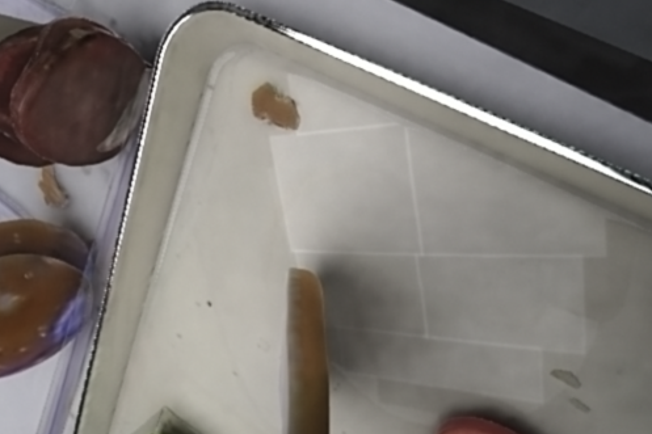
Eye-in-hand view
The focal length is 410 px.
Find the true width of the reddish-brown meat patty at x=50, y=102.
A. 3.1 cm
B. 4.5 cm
B
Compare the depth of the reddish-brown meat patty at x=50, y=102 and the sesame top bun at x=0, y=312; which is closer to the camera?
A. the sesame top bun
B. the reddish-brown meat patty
B
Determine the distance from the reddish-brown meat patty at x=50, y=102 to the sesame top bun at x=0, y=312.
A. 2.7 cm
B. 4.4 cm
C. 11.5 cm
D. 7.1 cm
C
